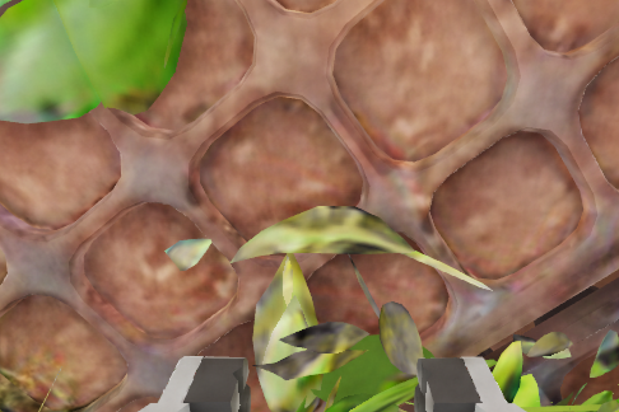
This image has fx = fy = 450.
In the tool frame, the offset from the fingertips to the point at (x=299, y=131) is 8 millimeters to the left, 55 millimeters up and 22 millimeters forward.
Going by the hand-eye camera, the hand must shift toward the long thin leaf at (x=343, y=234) up.
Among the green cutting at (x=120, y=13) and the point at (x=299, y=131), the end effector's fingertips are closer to the point at (x=299, y=131).
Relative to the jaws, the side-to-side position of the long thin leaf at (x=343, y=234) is 3 millimeters to the right.
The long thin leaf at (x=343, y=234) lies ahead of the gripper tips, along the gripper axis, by 15 millimeters.
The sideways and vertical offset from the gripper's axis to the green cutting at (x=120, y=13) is 42 millimeters to the left and 80 millimeters up.
